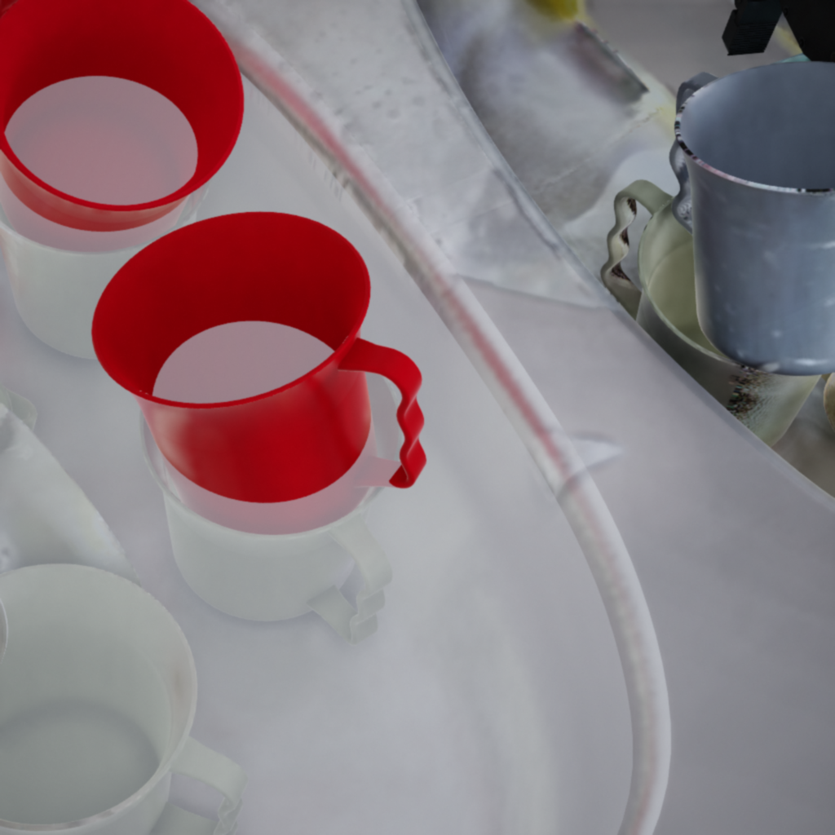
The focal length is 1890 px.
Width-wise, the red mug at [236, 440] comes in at 8.3 cm.
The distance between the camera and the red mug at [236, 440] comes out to 58.4 cm.
